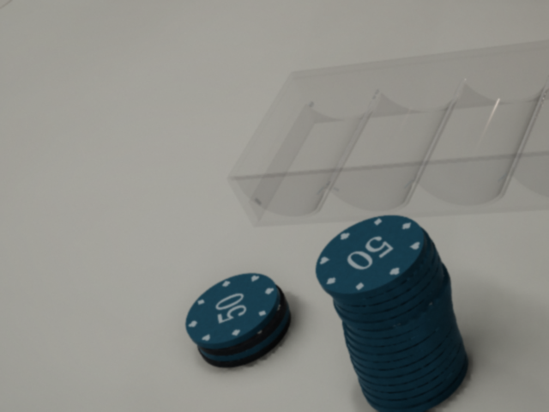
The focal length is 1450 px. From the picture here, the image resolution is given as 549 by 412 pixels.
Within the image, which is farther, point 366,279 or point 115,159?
point 115,159

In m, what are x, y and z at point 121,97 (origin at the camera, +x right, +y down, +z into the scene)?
(-0.080, -0.057, 0.760)

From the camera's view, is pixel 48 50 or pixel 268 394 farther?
pixel 48 50

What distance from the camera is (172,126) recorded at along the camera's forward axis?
28.07 inches

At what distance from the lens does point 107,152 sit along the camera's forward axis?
719mm

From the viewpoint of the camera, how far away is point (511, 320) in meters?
0.505

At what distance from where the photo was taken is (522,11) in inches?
26.16

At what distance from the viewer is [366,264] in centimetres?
47.7

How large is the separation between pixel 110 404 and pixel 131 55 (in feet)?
0.934

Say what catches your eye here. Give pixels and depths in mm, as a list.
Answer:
- clear chip box (435, 129): 610 mm
- blue chip (434, 373): 482 mm
- black chip (234, 365): 545 mm

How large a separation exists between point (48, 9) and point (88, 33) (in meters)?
0.065

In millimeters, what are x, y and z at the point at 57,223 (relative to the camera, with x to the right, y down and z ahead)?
(-103, 8, 685)

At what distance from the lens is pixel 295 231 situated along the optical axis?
23.64 inches

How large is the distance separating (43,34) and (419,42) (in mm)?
279

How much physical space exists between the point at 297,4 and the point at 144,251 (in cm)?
19.2

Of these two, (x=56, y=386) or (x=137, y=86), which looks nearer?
(x=56, y=386)

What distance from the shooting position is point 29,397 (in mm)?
584

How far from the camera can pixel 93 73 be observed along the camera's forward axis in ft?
2.613
